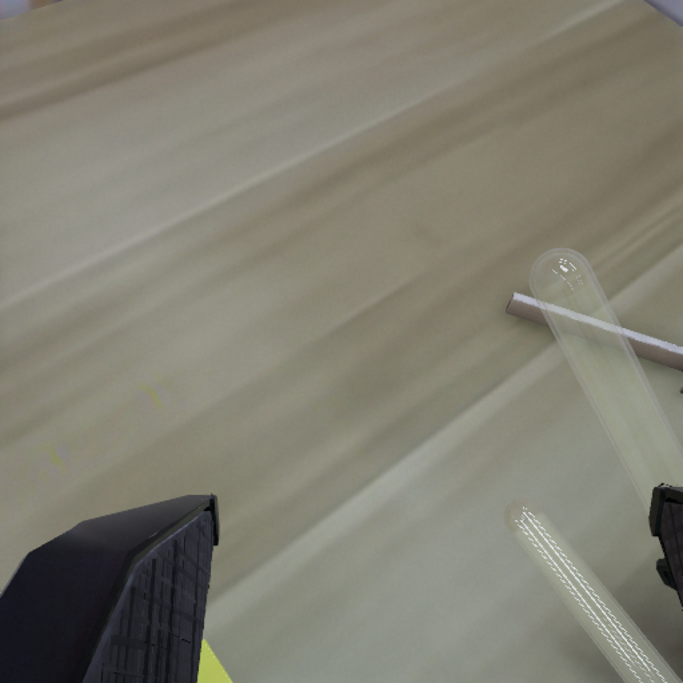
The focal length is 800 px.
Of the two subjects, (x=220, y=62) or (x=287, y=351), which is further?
(x=220, y=62)

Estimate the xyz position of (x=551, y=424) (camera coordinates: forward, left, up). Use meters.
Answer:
(0.310, -0.081, -0.032)

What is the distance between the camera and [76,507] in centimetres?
26.7

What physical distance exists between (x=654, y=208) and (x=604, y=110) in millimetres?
70

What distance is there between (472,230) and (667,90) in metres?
0.168

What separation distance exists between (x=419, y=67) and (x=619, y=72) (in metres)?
0.115

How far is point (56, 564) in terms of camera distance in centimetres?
5.2

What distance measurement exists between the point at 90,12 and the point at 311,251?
186 mm

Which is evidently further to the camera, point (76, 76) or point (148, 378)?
point (76, 76)

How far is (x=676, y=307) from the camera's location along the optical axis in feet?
1.159

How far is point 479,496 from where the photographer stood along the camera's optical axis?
0.289 meters

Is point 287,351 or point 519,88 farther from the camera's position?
point 519,88

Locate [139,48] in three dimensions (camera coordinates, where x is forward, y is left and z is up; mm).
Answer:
(399, 100, 145)

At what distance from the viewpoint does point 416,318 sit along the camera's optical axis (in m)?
0.330

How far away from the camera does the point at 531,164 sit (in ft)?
1.285

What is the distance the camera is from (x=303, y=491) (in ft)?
0.921

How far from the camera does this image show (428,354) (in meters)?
0.321
